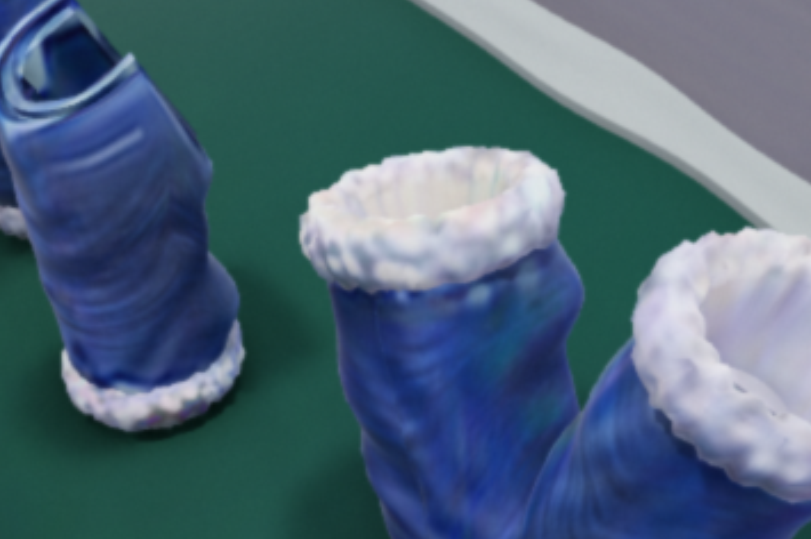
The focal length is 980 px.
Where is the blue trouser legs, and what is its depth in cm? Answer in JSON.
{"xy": [490, 295], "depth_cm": 25.2}
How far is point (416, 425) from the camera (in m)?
0.268
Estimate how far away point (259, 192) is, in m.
0.499
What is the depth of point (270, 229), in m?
0.478
